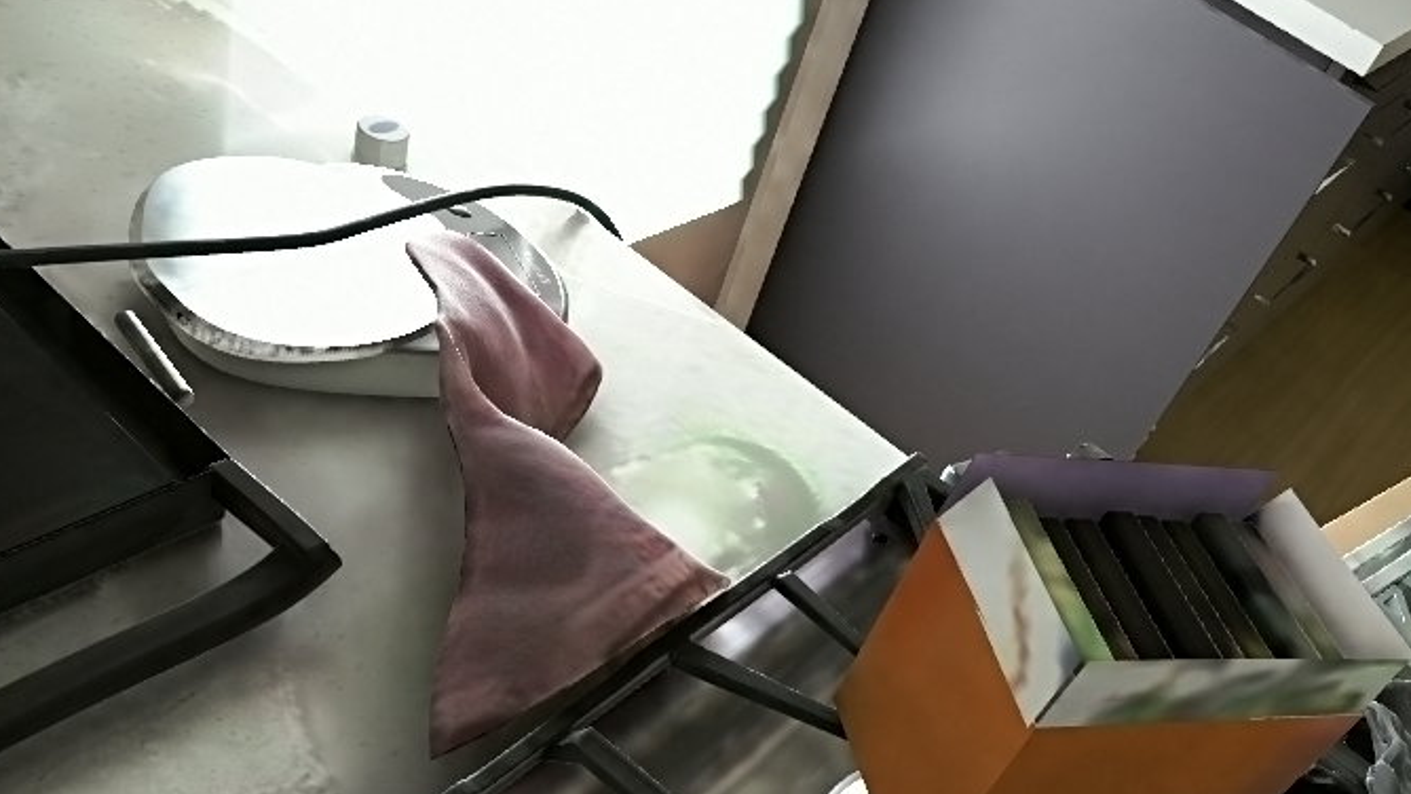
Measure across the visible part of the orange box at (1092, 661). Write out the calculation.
Physical size ≈ 19.4 cm
Edge pixels: (840, 685), (1398, 632)
Size in pixels = √((1398 − 840)² + (685 − 632)²) = 561 px
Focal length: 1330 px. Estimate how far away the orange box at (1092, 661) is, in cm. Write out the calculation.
Depth = focal length × physical size ÷ size in pixels = 1330 × 19.4 ÷ 561 = 46.0 cm
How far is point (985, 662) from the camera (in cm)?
42.5
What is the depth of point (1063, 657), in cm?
39.4
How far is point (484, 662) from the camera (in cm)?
48.3
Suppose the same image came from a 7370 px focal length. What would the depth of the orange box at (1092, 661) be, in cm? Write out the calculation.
Depth = focal length × physical size ÷ size in pixels = 7370 × 19.4 ÷ 561 = 254.9 cm
